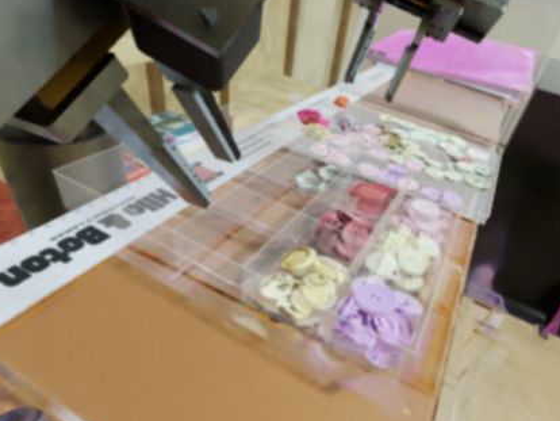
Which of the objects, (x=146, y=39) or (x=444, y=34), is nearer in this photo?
(x=146, y=39)

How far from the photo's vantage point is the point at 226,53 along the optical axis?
3.40 inches

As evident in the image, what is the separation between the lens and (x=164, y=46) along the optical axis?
0.092 m

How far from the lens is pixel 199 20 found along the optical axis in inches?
3.16

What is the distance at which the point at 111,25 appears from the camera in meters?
0.099

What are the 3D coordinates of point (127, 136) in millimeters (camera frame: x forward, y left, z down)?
(130, 49, -24)

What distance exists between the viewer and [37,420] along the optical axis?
13.9 cm

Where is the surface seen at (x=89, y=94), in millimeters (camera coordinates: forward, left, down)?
(98, 45, -28)

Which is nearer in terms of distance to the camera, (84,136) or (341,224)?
(341,224)

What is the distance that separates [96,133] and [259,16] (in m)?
0.534

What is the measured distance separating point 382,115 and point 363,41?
196 mm

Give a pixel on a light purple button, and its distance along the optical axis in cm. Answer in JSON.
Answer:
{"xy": [371, 293], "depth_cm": 20.1}

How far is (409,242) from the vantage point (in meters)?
0.248

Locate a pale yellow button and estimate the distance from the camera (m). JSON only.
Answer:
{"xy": [397, 238], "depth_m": 0.251}

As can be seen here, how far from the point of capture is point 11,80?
0.265ft

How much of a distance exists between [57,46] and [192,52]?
0.090 ft

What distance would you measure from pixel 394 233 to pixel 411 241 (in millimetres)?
14

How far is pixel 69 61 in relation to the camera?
0.093 m

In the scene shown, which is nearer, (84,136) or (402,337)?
(402,337)
